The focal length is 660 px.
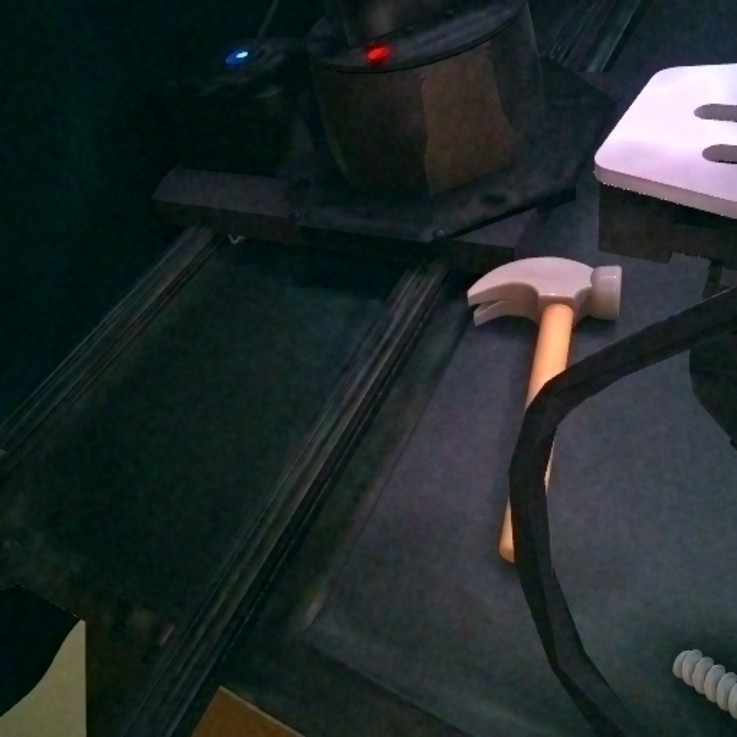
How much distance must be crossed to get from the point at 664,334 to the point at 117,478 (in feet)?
1.013

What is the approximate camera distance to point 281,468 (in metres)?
0.290

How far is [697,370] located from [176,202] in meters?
0.375

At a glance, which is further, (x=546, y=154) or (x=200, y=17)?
(x=200, y=17)

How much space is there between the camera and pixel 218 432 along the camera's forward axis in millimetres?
341

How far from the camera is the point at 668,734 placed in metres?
0.209

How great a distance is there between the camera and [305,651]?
253 millimetres

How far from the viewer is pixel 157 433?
0.350 meters

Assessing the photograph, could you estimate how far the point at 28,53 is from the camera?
34.2 cm

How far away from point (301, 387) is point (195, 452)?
0.063 m

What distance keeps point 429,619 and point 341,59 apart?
0.906 feet

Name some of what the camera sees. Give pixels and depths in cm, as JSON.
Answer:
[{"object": "hammer", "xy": [570, 282], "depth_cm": 32.0}]

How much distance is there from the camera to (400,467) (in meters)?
0.299

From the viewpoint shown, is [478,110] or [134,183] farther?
[134,183]

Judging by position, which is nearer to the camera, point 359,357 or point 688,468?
point 688,468

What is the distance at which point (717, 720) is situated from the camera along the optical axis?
8.19 inches

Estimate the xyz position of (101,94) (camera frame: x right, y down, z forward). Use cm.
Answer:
(-16.2, -16.6, 40.0)

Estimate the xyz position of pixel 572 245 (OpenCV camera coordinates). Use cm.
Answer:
(11.5, -7.0, 37.4)
